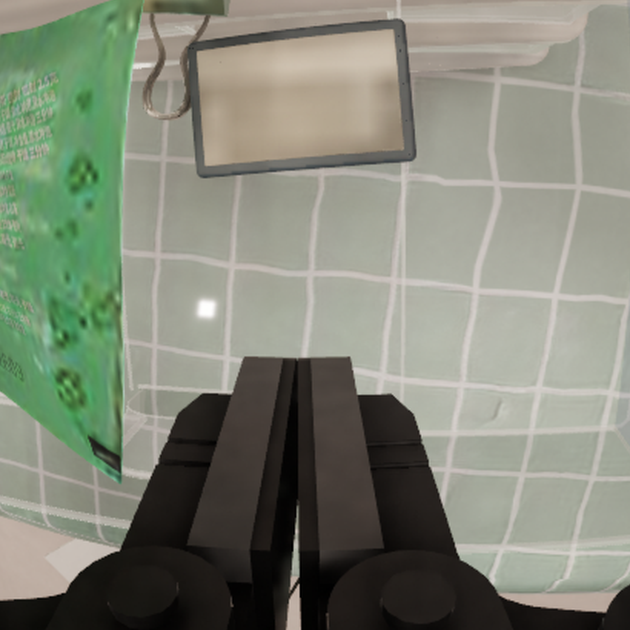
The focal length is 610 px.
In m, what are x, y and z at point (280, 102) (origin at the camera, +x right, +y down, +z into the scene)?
(-0.008, -0.048, 0.130)

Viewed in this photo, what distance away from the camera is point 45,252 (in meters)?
0.120

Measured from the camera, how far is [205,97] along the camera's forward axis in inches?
5.22

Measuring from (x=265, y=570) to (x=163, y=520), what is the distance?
0.012m

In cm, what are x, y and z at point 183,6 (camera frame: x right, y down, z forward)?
(-3.3, -7.6, 13.6)

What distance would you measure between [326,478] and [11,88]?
0.125 meters

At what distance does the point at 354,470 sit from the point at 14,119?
0.386 feet

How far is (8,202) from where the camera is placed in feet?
0.418

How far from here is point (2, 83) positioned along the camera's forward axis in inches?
5.16

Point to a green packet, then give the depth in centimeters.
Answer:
(42, 96), 11.7 centimeters

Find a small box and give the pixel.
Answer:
(318, 100)

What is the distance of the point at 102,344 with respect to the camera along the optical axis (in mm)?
116

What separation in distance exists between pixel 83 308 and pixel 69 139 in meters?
0.034

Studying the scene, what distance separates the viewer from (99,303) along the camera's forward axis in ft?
0.374

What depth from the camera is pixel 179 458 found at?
0.205 feet

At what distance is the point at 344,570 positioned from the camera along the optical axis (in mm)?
46
